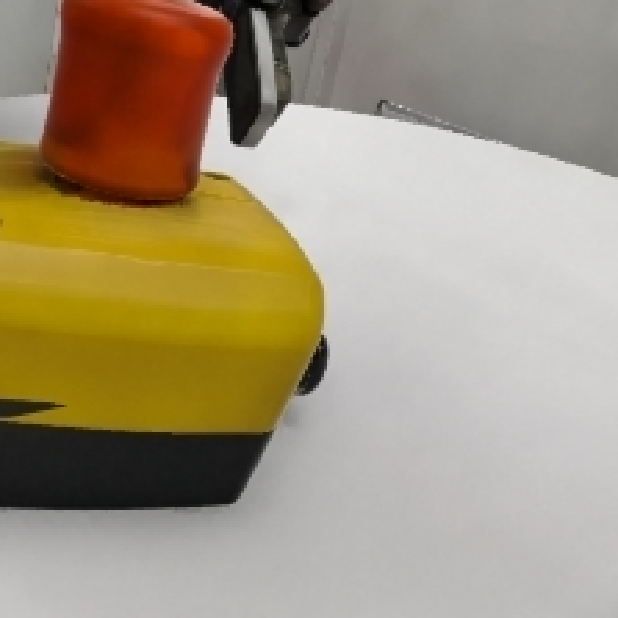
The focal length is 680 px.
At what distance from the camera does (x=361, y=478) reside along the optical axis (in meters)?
0.174

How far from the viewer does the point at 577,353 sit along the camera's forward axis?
0.269 meters

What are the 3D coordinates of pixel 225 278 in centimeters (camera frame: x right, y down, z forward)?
(-1.5, -0.6, 12.2)

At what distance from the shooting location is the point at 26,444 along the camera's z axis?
120mm

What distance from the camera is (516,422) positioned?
214 mm

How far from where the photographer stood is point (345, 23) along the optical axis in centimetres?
164.4

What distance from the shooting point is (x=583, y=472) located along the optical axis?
0.197 m

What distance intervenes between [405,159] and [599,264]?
17.6 centimetres

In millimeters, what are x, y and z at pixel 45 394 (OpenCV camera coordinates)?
(-46, 17, 115)

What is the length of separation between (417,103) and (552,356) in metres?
1.431

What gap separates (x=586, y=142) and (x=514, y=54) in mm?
255

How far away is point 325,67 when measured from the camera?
1667 millimetres

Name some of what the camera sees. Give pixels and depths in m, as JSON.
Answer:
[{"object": "yellow emergency stop box", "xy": [126, 369], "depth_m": 0.118}]

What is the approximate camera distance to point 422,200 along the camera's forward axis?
40.7 centimetres
